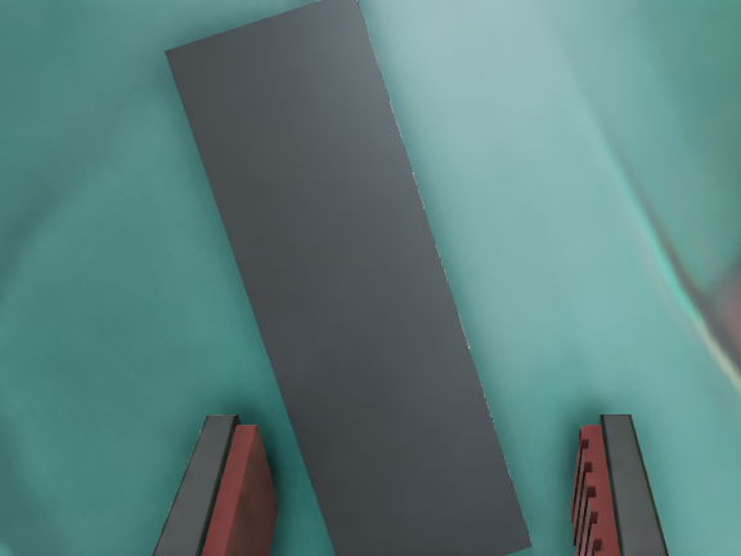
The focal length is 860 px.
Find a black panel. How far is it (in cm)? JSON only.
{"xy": [389, 313], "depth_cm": 13.7}
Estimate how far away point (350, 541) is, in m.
0.140
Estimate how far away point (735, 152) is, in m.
0.139
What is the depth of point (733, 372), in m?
0.142
